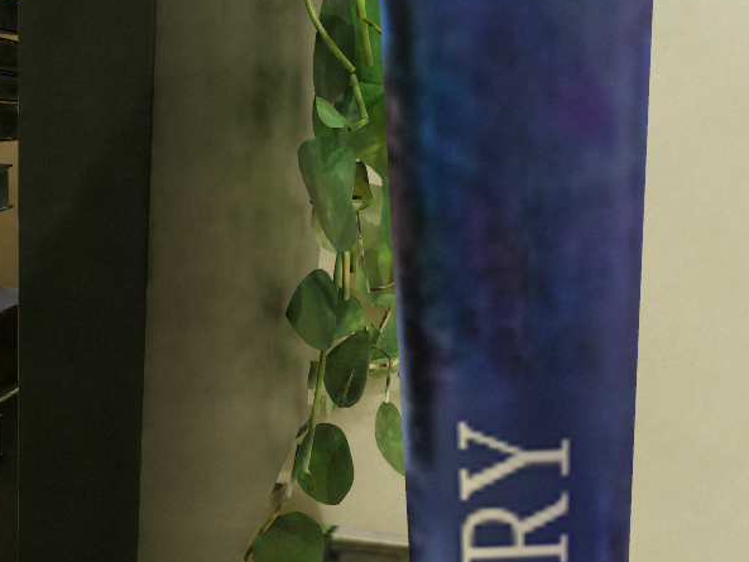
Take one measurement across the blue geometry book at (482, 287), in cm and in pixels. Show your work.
Physical span ≈ 2.8 cm
Opposite edges: (394, 287), (640, 287)
Apparent span = 640 − 394 = 246 px
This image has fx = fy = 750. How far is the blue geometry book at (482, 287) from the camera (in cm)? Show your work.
Depth = focal length × physical span / apparent span = 750 × 2.8 / 246 = 8.5 cm
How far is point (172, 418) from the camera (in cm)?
26.0
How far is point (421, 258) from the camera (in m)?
0.084
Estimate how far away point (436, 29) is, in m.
0.076
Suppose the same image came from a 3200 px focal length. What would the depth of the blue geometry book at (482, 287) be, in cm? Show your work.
Depth = focal length × physical span / apparent span = 3200 × 2.8 / 246 = 36.4 cm
